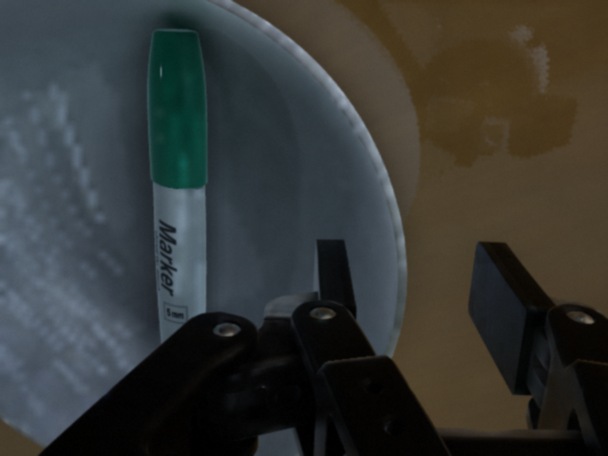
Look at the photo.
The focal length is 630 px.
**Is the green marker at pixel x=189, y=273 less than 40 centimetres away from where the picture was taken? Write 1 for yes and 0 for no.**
1

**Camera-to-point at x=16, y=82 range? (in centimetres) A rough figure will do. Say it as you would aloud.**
twenty-three centimetres

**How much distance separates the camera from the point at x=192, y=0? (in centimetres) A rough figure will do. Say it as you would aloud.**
nineteen centimetres

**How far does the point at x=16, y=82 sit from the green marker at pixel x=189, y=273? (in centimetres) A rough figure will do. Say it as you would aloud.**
nine centimetres

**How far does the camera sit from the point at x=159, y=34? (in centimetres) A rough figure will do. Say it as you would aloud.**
twenty-one centimetres

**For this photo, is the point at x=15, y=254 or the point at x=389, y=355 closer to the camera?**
the point at x=389, y=355

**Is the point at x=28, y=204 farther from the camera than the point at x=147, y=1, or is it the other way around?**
the point at x=28, y=204

